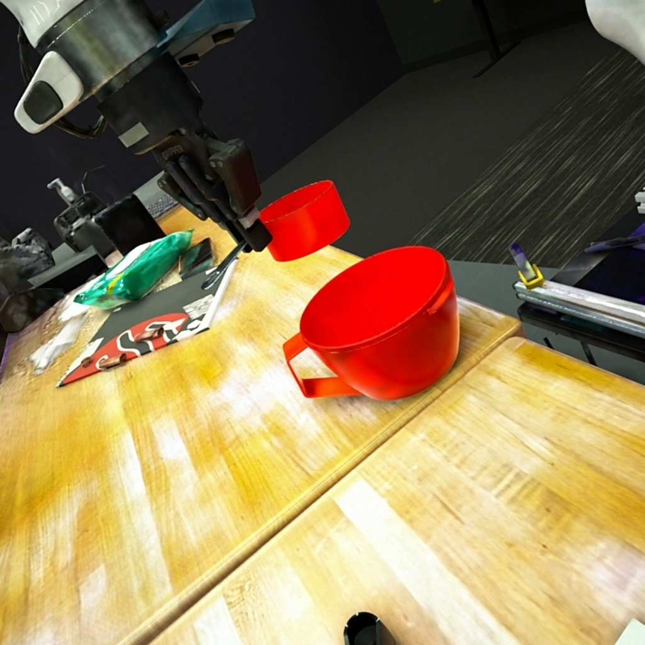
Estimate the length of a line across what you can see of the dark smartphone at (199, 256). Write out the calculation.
Actual size ≈ 7.6 cm
Edges: (179, 269), (213, 248)
Size in the image = √((213 − 179)² + (269 − 248)²) = 40 px
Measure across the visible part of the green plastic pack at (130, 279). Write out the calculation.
Actual size ≈ 24.8 cm
Edges: (96, 307), (193, 228)
Size in the image = √((193 − 96)² + (307 − 228)²) = 125 px
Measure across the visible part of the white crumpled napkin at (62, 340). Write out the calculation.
Actual size ≈ 14.2 cm
Edges: (35, 365), (89, 316)
Size in the image = √((89 − 35)² + (365 − 316)²) = 73 px
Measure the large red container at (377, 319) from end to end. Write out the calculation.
Actual size ≈ 15.0 cm
Edges: (284, 353), (457, 307)
Size in the image = √((457 − 284)² + (353 − 307)²) = 179 px
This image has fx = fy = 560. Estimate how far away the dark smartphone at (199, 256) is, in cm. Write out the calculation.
Depth = focal length × actual size / size in the image = 560 × 7.6 / 40 = 106.4 cm
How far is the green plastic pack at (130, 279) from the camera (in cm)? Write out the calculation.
Depth = focal length × actual size / size in the image = 560 × 24.8 / 125 = 111.1 cm
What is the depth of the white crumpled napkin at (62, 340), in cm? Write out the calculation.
Depth = focal length × actual size / size in the image = 560 × 14.2 / 73 = 108.9 cm
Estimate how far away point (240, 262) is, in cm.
96.4
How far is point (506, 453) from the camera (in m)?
0.387
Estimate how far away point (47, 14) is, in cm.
38.9
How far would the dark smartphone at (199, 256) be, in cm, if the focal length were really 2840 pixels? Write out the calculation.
Depth = focal length × actual size / size in the image = 2840 × 7.6 / 40 = 539.6 cm
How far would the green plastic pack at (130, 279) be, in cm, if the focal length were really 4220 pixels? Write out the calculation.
Depth = focal length × actual size / size in the image = 4220 × 24.8 / 125 = 837.2 cm
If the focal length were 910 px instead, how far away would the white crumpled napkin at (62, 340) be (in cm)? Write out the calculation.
Depth = focal length × actual size / size in the image = 910 × 14.2 / 73 = 177.0 cm
